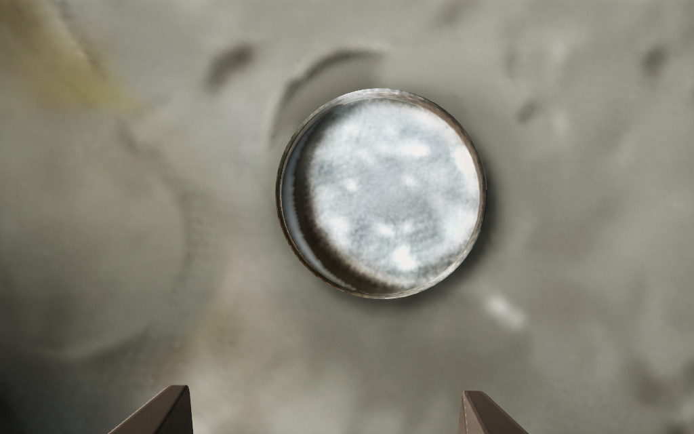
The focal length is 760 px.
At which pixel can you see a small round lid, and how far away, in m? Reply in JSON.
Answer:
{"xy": [356, 164], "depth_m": 0.342}

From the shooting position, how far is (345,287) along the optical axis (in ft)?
1.074

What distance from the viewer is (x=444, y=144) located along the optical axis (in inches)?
13.54

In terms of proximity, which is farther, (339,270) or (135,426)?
(339,270)

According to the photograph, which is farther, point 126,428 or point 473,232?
point 473,232

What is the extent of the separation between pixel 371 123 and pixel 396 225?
48mm

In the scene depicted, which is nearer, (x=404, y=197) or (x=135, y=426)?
(x=135, y=426)

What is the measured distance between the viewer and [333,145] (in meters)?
0.343

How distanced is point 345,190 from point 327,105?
3.9cm

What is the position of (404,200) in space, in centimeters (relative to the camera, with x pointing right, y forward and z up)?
(2.6, 34.1, 0.7)

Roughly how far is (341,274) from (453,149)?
76 mm

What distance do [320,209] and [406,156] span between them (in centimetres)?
4.6

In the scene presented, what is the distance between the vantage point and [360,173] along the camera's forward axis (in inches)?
13.46

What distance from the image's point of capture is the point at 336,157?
0.342 metres

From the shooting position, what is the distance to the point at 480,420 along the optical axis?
98 millimetres

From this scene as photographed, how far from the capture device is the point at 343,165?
0.342 m

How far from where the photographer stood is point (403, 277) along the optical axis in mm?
338

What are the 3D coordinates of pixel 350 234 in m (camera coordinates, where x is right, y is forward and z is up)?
(0.001, 0.339, -0.008)
